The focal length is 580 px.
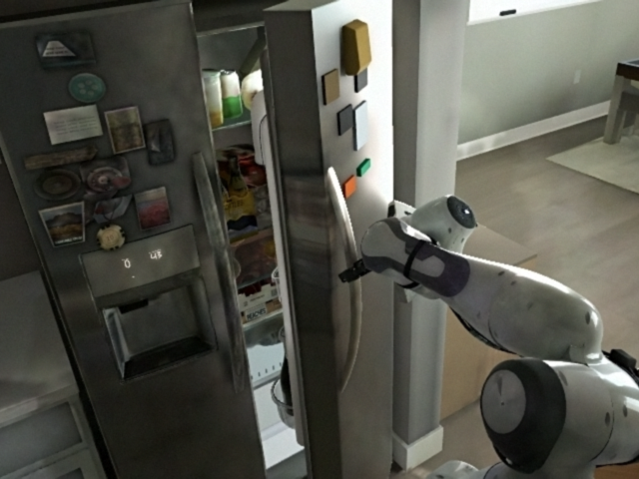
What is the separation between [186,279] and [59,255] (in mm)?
285

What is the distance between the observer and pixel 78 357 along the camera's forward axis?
134.3 centimetres

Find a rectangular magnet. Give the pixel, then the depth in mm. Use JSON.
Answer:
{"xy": [65, 48], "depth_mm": 1046}

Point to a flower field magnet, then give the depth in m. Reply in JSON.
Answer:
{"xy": [155, 198], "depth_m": 1.243}

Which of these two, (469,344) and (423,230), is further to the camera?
(469,344)

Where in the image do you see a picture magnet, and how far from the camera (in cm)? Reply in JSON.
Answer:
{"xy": [127, 135], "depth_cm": 116.2}

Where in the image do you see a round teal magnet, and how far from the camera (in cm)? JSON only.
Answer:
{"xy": [94, 91], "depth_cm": 109.9}

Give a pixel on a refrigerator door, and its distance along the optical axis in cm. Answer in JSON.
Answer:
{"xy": [183, 334], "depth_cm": 152.6}

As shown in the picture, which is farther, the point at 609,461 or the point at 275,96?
the point at 275,96

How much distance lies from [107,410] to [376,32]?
43.77 inches

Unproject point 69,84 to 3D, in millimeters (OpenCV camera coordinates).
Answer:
(-467, -290, 1075)

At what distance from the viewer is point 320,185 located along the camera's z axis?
1.16m

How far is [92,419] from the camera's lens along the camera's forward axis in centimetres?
228.2

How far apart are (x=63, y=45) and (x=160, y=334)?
75.0cm

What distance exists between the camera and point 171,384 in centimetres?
147.5

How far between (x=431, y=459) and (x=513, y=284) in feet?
5.82

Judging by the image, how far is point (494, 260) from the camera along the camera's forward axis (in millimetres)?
2323

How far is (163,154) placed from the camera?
1216 millimetres

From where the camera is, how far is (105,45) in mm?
1078

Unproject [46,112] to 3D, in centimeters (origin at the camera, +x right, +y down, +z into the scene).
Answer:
(-51.4, -23.9, 108.2)

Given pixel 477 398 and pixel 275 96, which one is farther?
pixel 477 398

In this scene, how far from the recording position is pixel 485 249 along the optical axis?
239.9 centimetres
